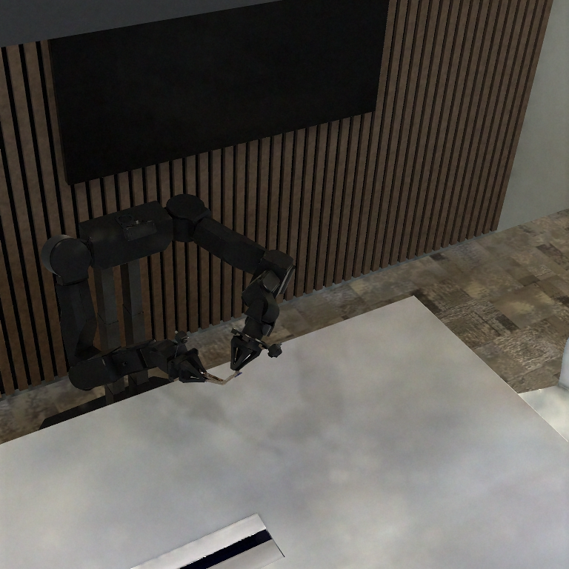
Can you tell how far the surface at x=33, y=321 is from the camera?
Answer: around 3.72 m
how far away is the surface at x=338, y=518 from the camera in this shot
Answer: around 2.24 m
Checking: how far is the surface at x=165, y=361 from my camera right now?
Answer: around 2.43 m
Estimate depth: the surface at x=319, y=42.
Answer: around 3.58 m
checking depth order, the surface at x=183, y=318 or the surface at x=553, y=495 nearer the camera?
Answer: the surface at x=553, y=495
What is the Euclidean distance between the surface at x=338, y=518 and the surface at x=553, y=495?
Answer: around 0.59 m
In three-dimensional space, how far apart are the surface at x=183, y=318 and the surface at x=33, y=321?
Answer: around 0.73 m
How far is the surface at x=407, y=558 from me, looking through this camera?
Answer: around 2.16 m
